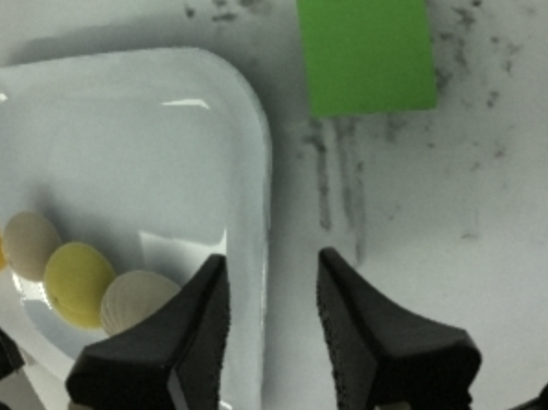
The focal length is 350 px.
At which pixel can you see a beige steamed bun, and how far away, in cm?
(24,238), 17.2 cm

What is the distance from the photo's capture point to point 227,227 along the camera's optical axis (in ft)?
0.48

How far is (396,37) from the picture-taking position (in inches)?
2.90

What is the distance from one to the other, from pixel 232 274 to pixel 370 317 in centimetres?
8.8

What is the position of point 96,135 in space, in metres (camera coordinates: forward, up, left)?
(0.158, 0.034, 0.091)

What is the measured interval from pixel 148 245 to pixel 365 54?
13.9cm

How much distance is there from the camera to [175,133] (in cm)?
14.0

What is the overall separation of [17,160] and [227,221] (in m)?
0.17

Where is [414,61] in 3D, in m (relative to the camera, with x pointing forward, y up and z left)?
(0.074, 0.034, -0.035)

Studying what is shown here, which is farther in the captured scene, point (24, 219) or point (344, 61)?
point (24, 219)

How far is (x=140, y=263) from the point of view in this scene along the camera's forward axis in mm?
177

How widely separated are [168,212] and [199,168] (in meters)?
0.03

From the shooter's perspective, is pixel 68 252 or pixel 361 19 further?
pixel 68 252

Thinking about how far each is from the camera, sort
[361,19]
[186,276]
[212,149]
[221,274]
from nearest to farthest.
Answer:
1. [361,19]
2. [221,274]
3. [212,149]
4. [186,276]

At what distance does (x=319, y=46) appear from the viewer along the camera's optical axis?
0.266 feet

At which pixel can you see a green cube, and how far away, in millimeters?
[346, 35], 78 millimeters

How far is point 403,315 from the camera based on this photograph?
0.240 feet

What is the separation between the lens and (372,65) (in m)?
0.08

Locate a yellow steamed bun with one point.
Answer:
[87, 280]

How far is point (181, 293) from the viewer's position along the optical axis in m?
0.09
